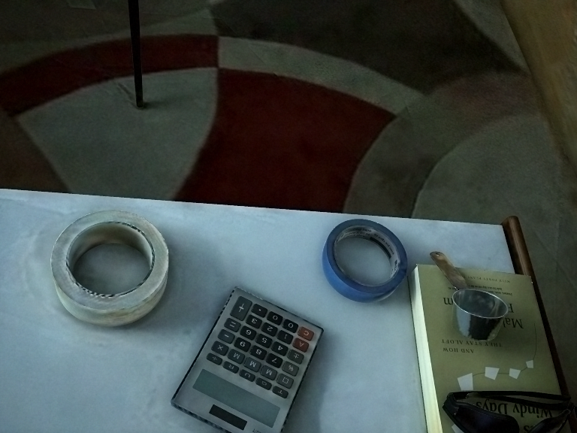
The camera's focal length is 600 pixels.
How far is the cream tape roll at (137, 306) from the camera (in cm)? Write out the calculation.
Actual size ≈ 10.9 cm
Edges: (54, 282), (168, 253)
Size in the image = sqrt((168 - 54)^2 + (282 - 253)^2) = 118 px
Depth = focal length * actual size / size in the image = 600 * 10.9 / 118 = 55.4 cm
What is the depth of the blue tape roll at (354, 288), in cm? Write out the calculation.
Actual size ≈ 9.4 cm
Edges: (326, 239), (400, 283)
Size in the image = sqrt((400 - 326)^2 + (283 - 239)^2) = 86 px
Depth = focal length * actual size / size in the image = 600 * 9.4 / 86 = 65.6 cm
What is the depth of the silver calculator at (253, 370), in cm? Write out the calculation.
Actual size ≈ 10.4 cm
Edges: (202, 345), (298, 393)
Size in the image = sqrt((298 - 202)^2 + (393 - 345)^2) = 107 px
Depth = focal length * actual size / size in the image = 600 * 10.4 / 107 = 58.3 cm
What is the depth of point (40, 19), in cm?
131.5
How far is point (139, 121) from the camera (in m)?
1.227
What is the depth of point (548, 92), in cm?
157.6
